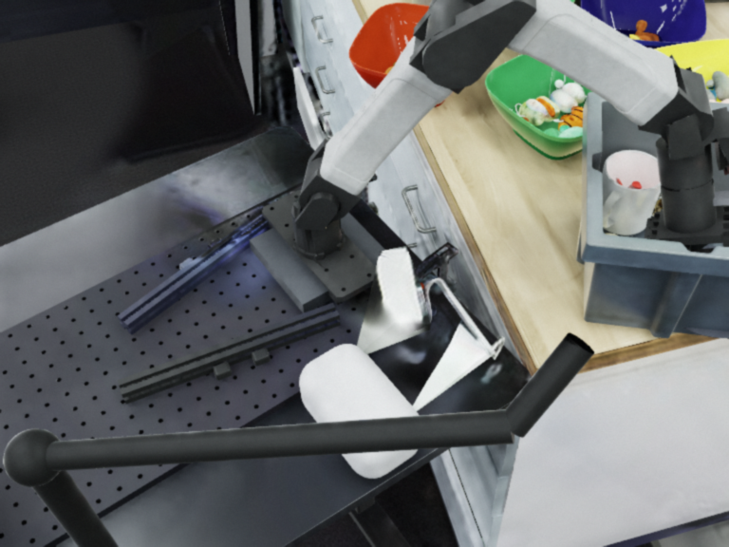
From this vantage point, how far off is the white plush animal located at (x=562, y=99), in centimetres? Round it. Number only. -> 127
Identify whichever of the white rounded block located at (x=324, y=386) and the point at (x=551, y=141) lies farther from the camera. -> point at (x=551, y=141)
How far away from the viewer does the point at (x=451, y=252) sit, in centimetres? Round it. Number only. -> 110
Less than 90 centimetres from the camera: is that where the point at (x=260, y=429) is? (Y/N) -> Y
Depth reading at the point at (x=194, y=220), in centimetres? Round it. Number only. -> 120
Would you say the point at (x=421, y=401) is behind the point at (x=125, y=240), depth-wise, from the camera's view? (Y/N) -> N
Camera-to-point at (x=60, y=370) range, in centimetres? Round it. Number only. -> 102
